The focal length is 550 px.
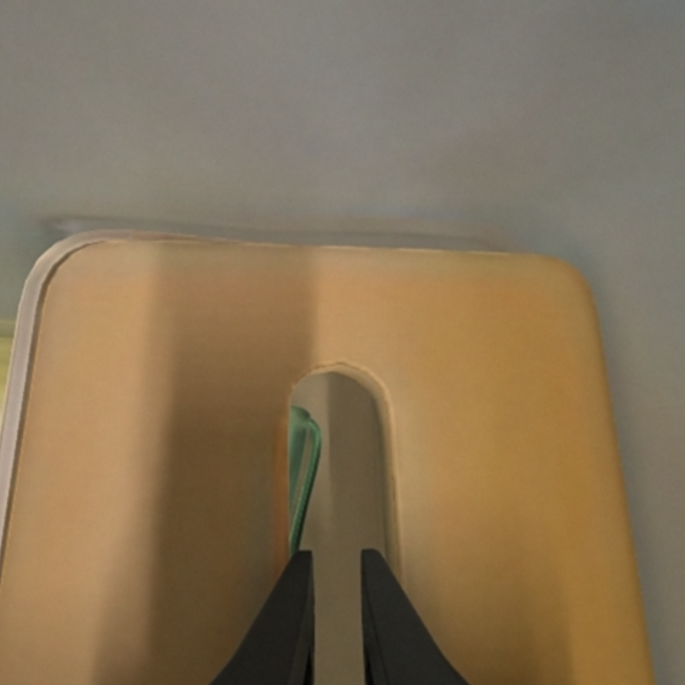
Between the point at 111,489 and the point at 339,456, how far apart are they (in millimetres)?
122

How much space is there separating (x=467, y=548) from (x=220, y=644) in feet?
0.152

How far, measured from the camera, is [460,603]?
103 mm

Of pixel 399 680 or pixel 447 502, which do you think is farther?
pixel 447 502

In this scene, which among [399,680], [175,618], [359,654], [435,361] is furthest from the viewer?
[359,654]

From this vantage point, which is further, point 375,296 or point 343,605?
point 343,605

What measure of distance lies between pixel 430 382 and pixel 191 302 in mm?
50

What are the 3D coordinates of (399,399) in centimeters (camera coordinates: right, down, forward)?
(1.1, 1.1, 10.9)

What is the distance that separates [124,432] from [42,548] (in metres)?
0.021

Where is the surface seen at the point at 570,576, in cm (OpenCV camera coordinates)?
(4.3, 4.4, 10.9)

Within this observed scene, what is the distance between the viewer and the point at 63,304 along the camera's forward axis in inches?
3.89

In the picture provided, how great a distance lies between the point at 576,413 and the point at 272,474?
6.4 cm

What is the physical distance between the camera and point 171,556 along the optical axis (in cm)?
9.4

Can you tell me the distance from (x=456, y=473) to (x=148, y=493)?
5.7 cm

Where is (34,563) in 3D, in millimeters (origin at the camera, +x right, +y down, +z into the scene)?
(-49, 35, 89)

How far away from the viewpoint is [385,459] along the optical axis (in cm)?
11.1

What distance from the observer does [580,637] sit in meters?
0.107

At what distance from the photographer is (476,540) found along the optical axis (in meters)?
0.107

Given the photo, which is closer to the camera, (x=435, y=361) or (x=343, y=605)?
(x=435, y=361)

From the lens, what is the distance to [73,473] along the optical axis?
0.093 m

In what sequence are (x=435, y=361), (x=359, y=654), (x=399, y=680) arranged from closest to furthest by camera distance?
1. (x=399, y=680)
2. (x=435, y=361)
3. (x=359, y=654)

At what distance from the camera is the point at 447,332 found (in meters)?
0.115

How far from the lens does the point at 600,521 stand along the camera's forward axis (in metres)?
0.113
